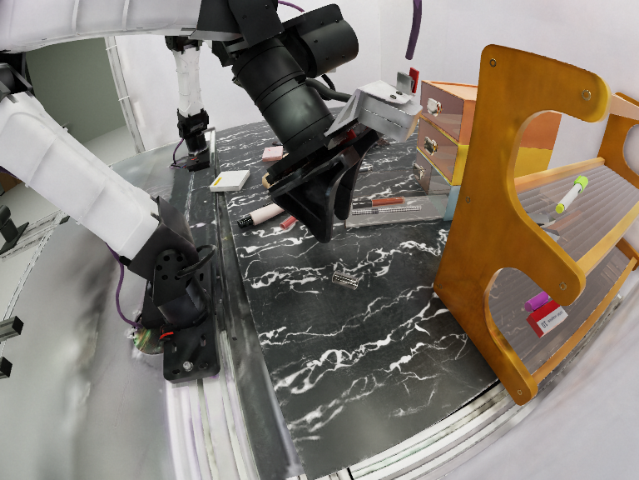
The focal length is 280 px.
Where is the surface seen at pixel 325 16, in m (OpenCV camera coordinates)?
(0.006, -0.217, 0.213)

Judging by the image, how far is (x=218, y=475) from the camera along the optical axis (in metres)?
0.206

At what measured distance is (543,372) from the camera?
0.723 feet

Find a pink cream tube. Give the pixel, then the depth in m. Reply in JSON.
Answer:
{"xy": [255, 215], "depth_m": 0.490}

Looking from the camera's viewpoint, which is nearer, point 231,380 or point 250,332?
point 231,380

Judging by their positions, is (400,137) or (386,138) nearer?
(400,137)

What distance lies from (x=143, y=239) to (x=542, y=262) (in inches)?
13.91

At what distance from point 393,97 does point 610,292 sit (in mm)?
464

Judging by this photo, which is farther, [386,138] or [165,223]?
[386,138]

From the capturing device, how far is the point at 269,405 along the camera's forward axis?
0.272m

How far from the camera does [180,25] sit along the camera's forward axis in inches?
6.03

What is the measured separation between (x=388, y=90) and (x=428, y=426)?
1.025 feet

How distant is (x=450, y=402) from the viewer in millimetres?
245

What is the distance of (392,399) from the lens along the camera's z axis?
25.8 cm

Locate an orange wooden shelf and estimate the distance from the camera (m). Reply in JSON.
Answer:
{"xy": [480, 273], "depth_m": 0.263}

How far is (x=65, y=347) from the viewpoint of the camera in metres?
0.302

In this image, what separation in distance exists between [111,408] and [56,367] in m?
0.153

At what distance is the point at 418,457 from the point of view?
21.8 cm

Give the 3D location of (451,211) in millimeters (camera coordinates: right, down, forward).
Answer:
(236, -51, 464)

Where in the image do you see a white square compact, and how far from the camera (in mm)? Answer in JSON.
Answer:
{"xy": [225, 182], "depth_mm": 619}
